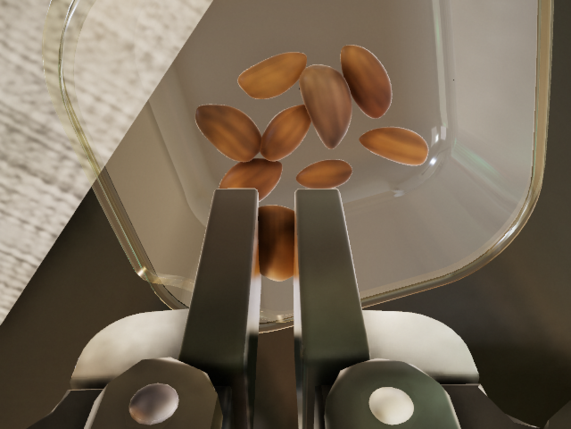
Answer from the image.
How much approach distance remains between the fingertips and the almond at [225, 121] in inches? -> 1.7
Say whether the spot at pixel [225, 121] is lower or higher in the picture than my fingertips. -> higher
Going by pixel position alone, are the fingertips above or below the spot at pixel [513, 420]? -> above
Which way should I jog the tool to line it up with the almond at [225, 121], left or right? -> left
